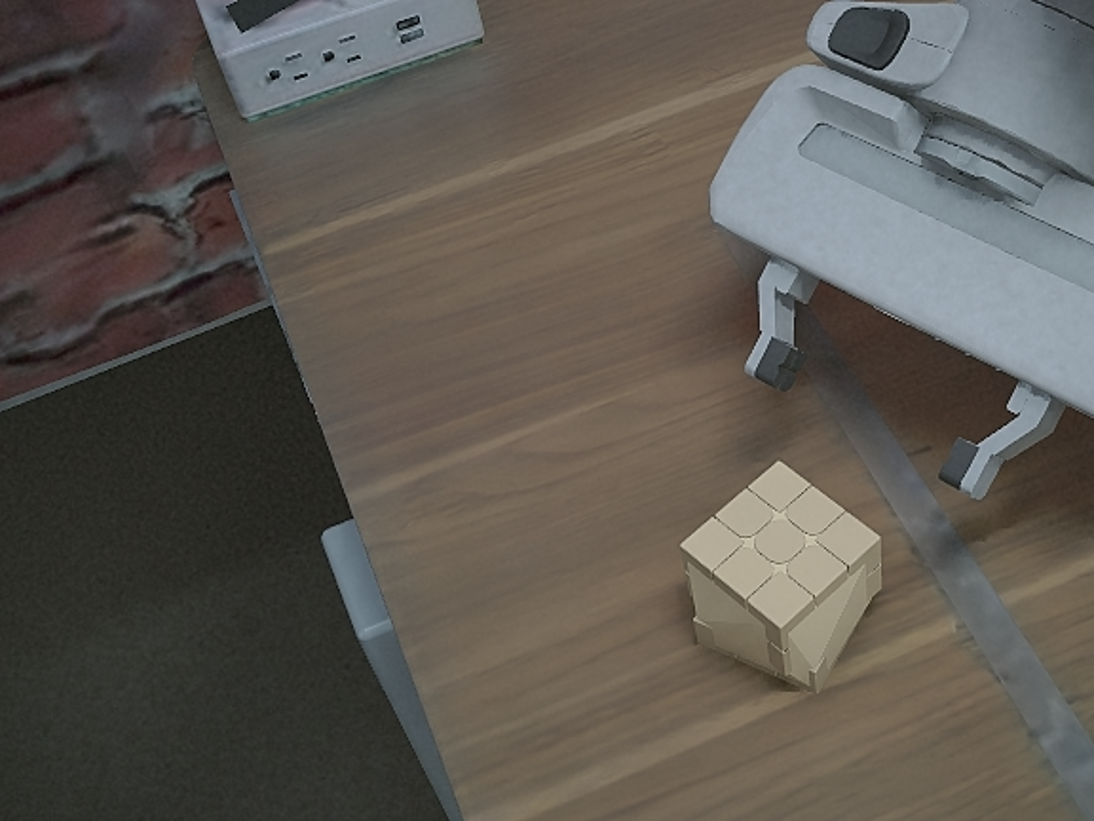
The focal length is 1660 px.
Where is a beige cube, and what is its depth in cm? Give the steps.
Pixel: (785, 555)
Opposite edges: (727, 655), (823, 494)
Size in pixels = sqrt((823 - 727)^2 + (655 - 494)^2) = 187 px
Physical size ≈ 7.6 cm
Depth = focal length * physical size / size in pixels = 1660 * 7.6 / 187 = 67.5 cm
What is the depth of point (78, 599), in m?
1.779
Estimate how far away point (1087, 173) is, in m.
0.597
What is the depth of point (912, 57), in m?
0.615
